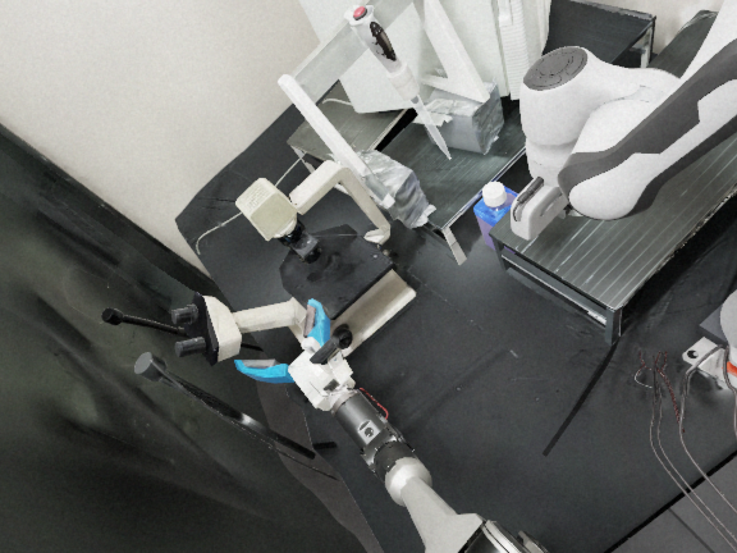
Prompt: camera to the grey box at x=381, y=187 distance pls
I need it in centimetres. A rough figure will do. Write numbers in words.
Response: Eighty-four centimetres.

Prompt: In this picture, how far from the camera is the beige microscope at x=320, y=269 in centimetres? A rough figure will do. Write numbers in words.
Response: Ninety-seven centimetres.

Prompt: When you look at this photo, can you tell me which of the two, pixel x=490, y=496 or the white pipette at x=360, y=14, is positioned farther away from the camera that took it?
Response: Pixel x=490, y=496.

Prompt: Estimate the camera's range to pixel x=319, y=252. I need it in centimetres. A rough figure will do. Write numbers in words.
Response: Eighty-eight centimetres.

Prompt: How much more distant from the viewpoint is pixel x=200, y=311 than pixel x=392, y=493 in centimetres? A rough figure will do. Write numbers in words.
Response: Twenty-four centimetres.

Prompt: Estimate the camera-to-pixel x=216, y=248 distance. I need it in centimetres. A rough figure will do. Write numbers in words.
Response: One hundred forty centimetres.

